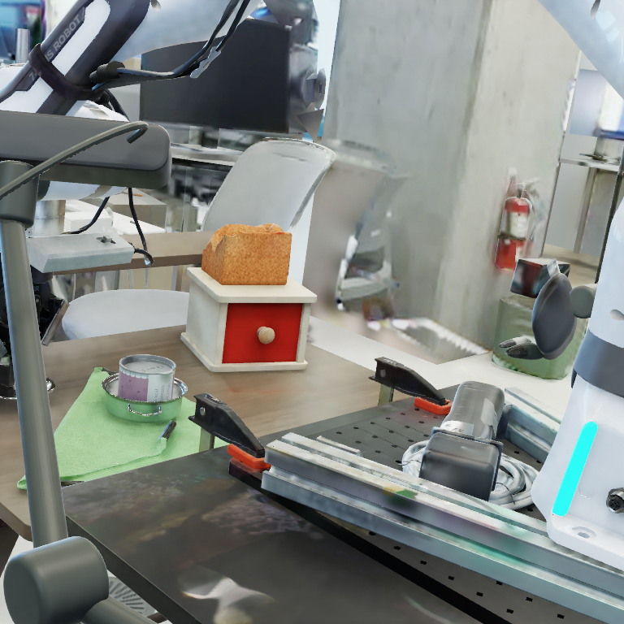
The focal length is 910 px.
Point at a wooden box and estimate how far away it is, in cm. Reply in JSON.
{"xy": [216, 333], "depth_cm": 124.0}
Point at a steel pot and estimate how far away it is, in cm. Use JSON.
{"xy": [159, 410], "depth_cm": 101.8}
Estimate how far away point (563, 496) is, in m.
0.656
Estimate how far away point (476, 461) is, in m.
0.716
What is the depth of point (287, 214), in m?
2.327
